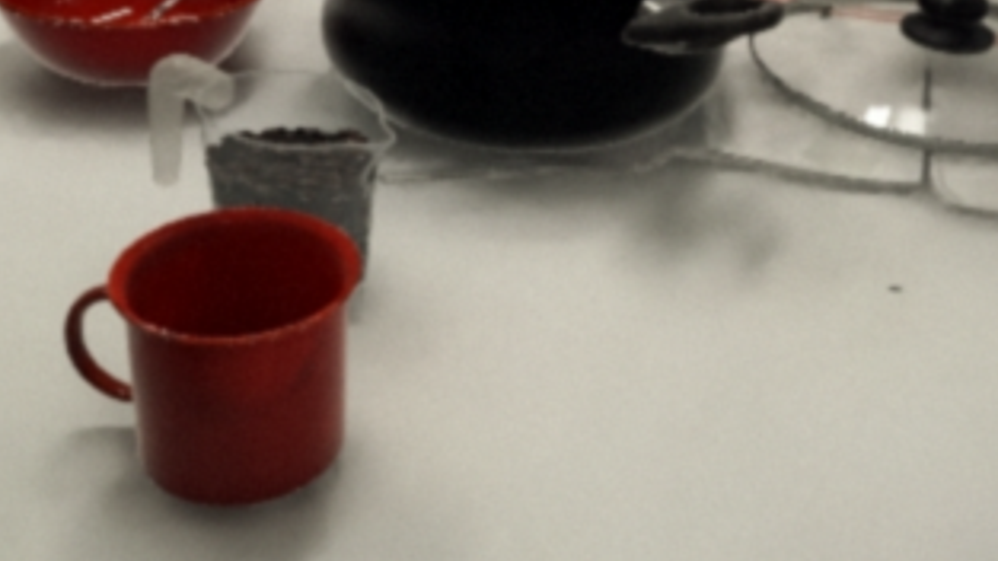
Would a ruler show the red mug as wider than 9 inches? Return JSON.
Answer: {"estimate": false}
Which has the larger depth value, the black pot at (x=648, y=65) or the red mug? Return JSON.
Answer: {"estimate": "black pot"}
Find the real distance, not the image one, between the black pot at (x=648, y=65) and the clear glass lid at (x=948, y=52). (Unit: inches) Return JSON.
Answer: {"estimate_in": 8.7}
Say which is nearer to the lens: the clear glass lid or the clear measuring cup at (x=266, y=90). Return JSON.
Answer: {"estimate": "clear measuring cup"}
